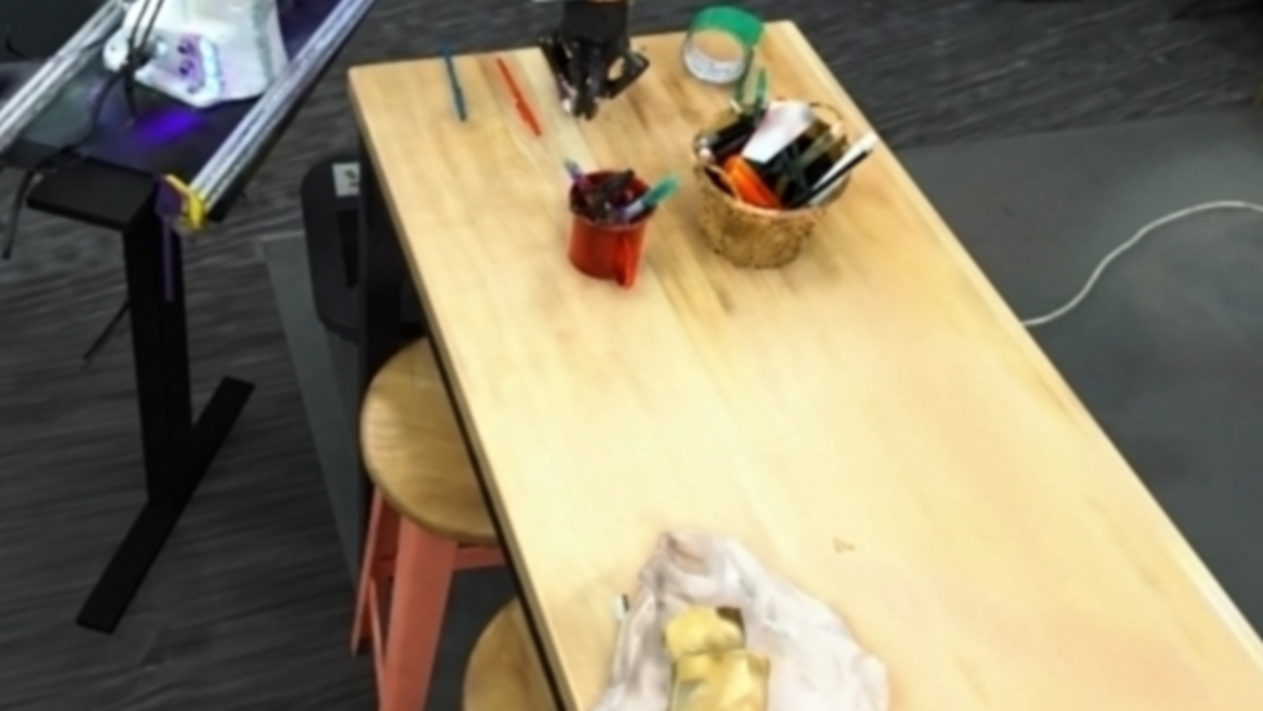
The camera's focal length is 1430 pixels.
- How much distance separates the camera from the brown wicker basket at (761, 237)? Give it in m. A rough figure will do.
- 1.5 m
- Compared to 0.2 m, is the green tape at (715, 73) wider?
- no
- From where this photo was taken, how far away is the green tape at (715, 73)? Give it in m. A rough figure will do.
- 1.8 m
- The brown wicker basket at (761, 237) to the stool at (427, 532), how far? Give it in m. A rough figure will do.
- 0.5 m
